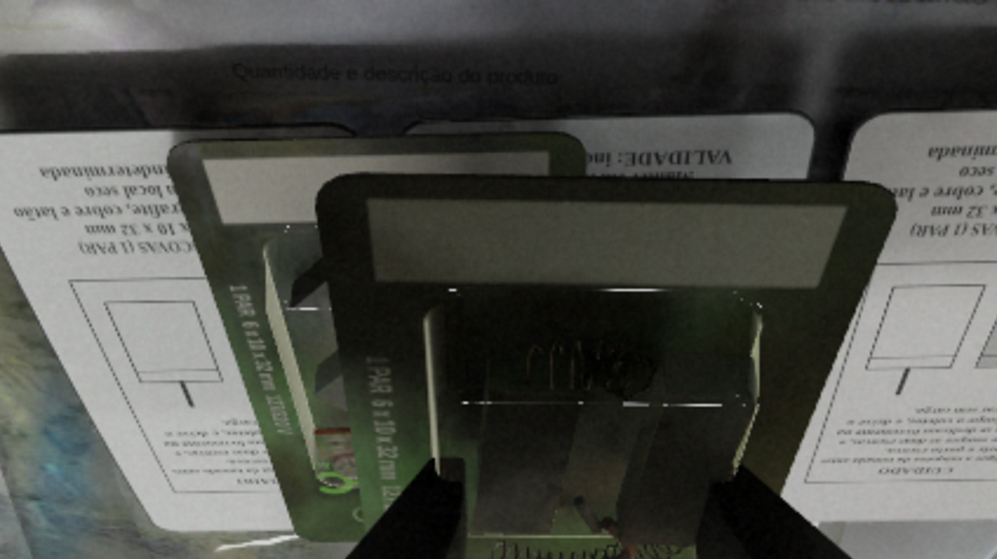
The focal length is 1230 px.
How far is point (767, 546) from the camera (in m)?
0.120
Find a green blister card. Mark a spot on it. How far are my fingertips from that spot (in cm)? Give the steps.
Where the fingertips would meet: at (593, 478), depth ≈ 14.4 cm
Green blister card: at (584, 506), depth ≈ 14.4 cm
Ahead = object depth − fingertip depth = 14.4 − 14.4 = 0.0 cm
Right of the fingertips ≈ -0.1 cm
Down from the fingertips ≈ 0.3 cm
Total distance = √(ahead² + right² + down²) = √(0.0² + (-0.1)² + 0.3²) = 0.3 cm
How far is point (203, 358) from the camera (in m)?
0.197
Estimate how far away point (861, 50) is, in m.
0.163
